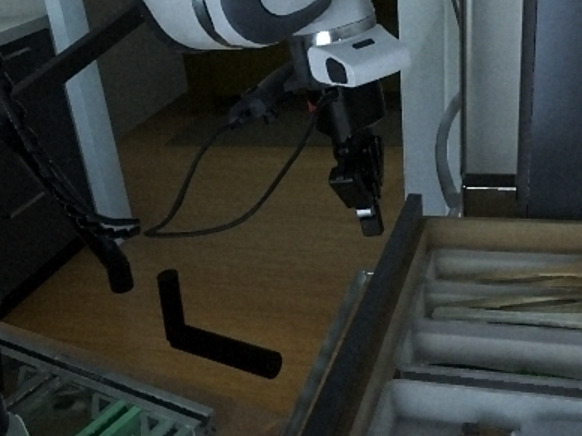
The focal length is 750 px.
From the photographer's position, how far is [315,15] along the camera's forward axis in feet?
2.223

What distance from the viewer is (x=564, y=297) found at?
2.947 feet

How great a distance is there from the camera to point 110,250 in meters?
1.113

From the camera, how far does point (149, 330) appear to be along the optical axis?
2.428 metres

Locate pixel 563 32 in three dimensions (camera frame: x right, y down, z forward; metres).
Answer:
(0.323, -0.220, 0.916)

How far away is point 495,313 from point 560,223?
172 millimetres

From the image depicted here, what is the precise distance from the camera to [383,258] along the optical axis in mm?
898

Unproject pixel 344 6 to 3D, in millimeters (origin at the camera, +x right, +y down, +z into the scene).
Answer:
(49, -192, 705)

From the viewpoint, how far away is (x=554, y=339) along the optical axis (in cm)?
84.0

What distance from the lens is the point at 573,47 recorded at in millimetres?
920

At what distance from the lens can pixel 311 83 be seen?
0.761 m

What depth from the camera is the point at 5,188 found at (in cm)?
250.4

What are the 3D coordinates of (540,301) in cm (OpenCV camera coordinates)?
(30.7, 10.4, 92.6)
